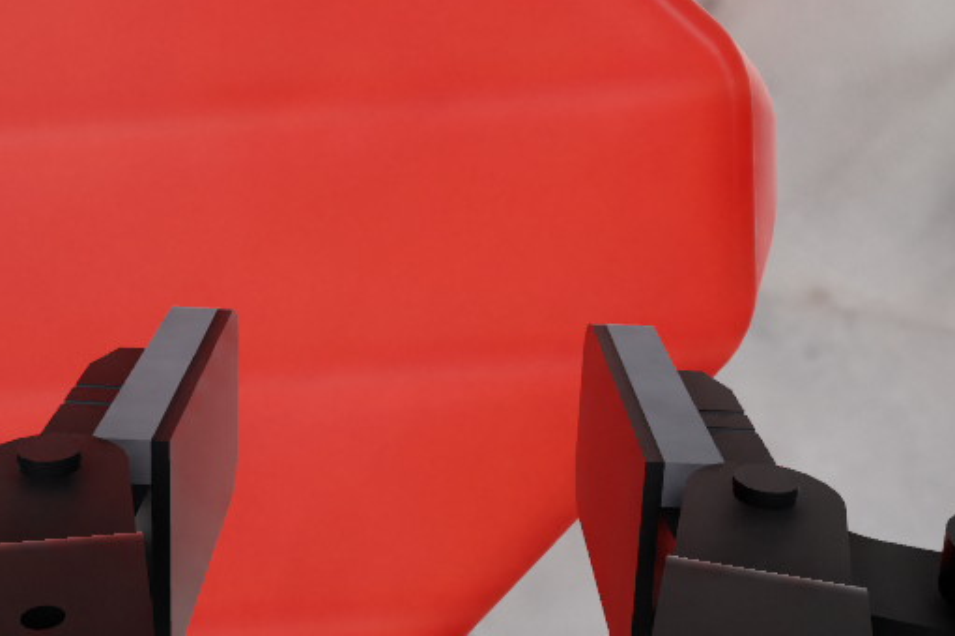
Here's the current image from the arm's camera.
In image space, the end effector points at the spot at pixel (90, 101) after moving up.
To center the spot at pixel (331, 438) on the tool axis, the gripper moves 16 mm left and 50 mm down.
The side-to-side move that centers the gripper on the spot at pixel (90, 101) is 59 mm left.
